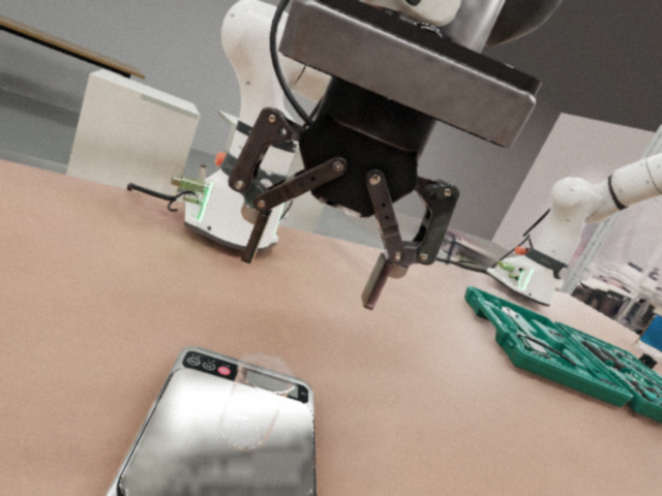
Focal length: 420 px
the spot at (471, 363) z distance from camera (cm)	74.8
range to the small clear cup at (248, 403) (cm)	31.9
the green toolbox at (635, 375) depth (from camera) (cm)	97.5
